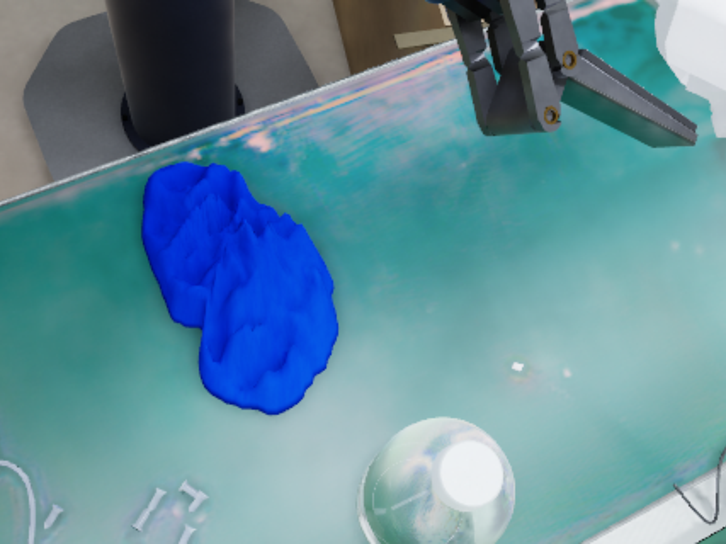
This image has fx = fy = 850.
Operator: how far away is the surface at [621, 118] from the camera in this shot
Report lengths in cm. Digits only.
Robot: 30.8
Operator: What's the range from the camera to the blue cloth located at [255, 317] in cm? Digits only.
Robot: 61.5
Operator: Would you say the surface at [483, 12] or the surface at [618, 138] is farther from the camera?
Robot: surface at [618, 138]
Operator: I'm trying to figure out if the surface at [570, 330] or the surface at [279, 46] is closer to the camera. Which?
Robot: surface at [570, 330]
Operator: is the camera less than 30 centimeters away from the surface at [310, 420]
Robot: no
Operator: If you measured straight from the blue cloth located at [255, 317] to the surface at [621, 118] with a ruler, what would you get in cm? Digits only.
Robot: 36.2
Operator: the camera and the surface at [510, 402] less than 30 centimeters apart?
Robot: no
Operator: Distance of the surface at [483, 12] relative to the surface at [510, 402] in cm? Digits only.
Robot: 41.1
